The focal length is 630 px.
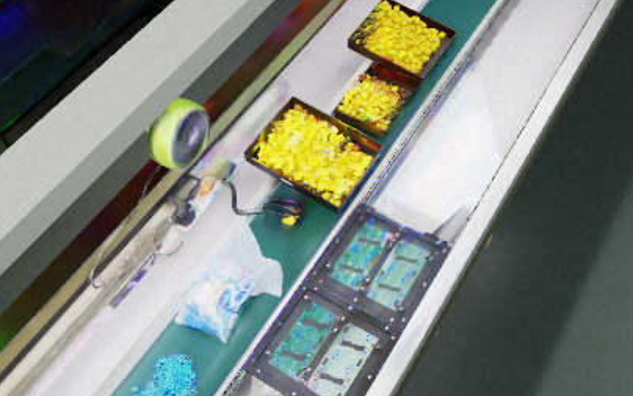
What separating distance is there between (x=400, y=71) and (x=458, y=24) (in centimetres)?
30.6

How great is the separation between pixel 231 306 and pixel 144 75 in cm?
84.8

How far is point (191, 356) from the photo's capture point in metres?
1.443

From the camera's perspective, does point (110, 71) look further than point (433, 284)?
No

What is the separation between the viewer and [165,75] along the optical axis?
717 millimetres

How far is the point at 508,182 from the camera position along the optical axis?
164.3 centimetres

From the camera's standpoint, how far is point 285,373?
4.622 ft

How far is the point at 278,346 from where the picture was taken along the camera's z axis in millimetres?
1448

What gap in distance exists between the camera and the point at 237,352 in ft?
4.717

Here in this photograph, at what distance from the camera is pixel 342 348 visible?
4.694ft

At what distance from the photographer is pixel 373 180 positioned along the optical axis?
1685 mm

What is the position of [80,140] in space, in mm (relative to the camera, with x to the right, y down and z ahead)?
(-255, -62, 670)

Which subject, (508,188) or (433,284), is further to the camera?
(508,188)

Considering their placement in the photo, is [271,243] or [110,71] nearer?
[110,71]

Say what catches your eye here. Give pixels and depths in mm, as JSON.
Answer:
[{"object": "black fixture tray", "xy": [345, 309], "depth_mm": 1479}, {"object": "conveyor workbench", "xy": [441, 295], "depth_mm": 1478}, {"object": "green circuit board panel", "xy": [303, 335], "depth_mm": 1456}]

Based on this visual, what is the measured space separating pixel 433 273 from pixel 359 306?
194mm

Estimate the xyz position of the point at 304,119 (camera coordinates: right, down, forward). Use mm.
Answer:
(-32, -212, 1703)

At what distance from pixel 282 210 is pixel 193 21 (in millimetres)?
922
